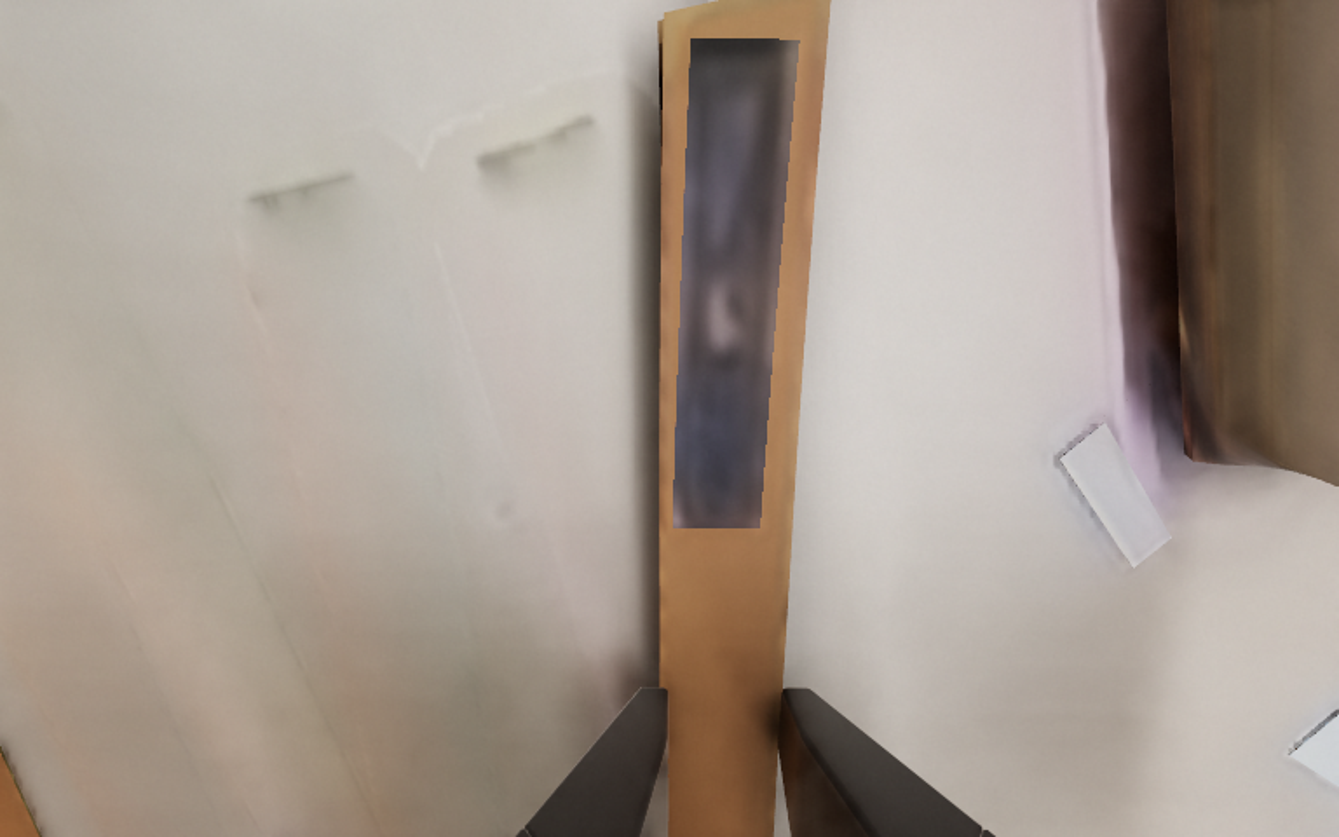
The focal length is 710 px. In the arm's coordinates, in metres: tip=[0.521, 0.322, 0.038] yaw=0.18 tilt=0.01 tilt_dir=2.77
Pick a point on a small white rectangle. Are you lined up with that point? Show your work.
Small white rectangle: pixel (1095, 469)
Where the gripper would land: (724, 668)
Offset right in the image ≈ 0.052 m
Offset up in the image ≈ 0.031 m
Image right, in the arm's axes = (cos(yaw), sin(yaw)) = (cos(0.18), sin(0.18)) = (0.984, 0.179)
Image up, in the arm's axes = (-sin(yaw), cos(yaw)) = (-0.179, 0.984)
Move = offset right × image right + offset up × image up = 0.052 × (0.984, 0.179) + 0.031 × (-0.179, 0.984) = (0.046, 0.040) m
New position = tip + move = (0.521, 0.322) + (0.046, 0.040) = (0.567, 0.362) m
Length of the move = √(0.046² + 0.040²) = 0.061 m
Lined up (within 0.02 m)? 0.061 ≥ 0.02, so no
